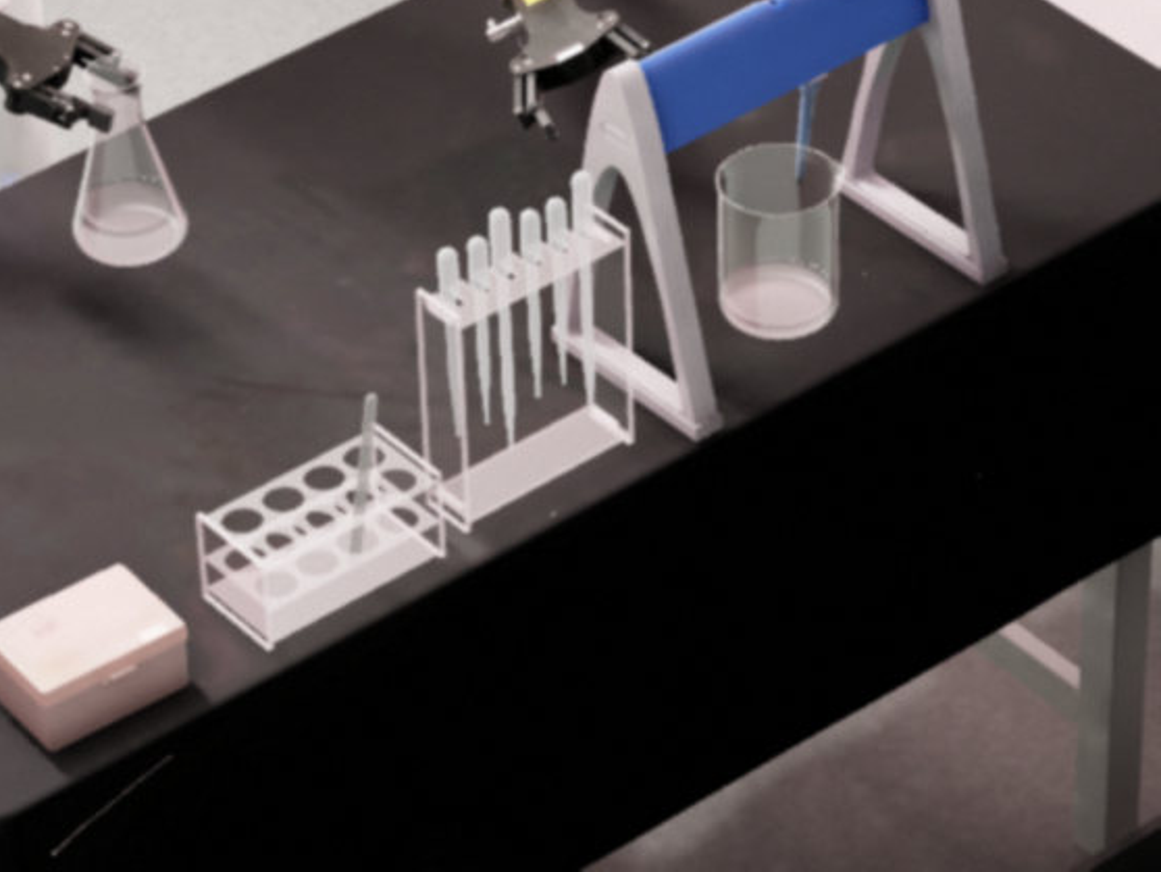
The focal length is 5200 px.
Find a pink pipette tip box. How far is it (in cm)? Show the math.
Location: (50, 671)
Edges: (56, 593), (117, 720)
Size in pixels = √((117 − 56)² + (720 − 593)²) = 141 px
True size ≈ 9.8 cm
Distance from the camera = focal length × true size / size in pixels = 5200 × 9.8 / 141 = 361.4 cm
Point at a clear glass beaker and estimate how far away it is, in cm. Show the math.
Location: (764, 250)
Edges: (781, 143), (781, 338)
Size in pixels = 338 − 143 = 195 px
True size ≈ 14.3 cm
Distance from the camera = focal length × true size / size in pixels = 5200 × 14.3 / 195 = 381.3 cm
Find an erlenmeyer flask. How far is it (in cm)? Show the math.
Location: (123, 180)
Edges: (130, 56), (130, 266)
Size in pixels = 266 − 56 = 210 px
True size ≈ 15.7 cm
Distance from the camera = focal length × true size / size in pixels = 5200 × 15.7 / 210 = 388.8 cm
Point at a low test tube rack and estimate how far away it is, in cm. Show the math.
Location: (250, 590)
Edges: (204, 596), (440, 475)
Size in pixels = √((440 − 204)² + (596 − 475)²) = 265 px
True size ≈ 18.5 cm
Distance from the camera = focal length × true size / size in pixels = 5200 × 18.5 / 265 = 363.0 cm
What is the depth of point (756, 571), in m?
3.839
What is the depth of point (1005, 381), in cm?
391.9
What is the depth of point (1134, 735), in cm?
436.0
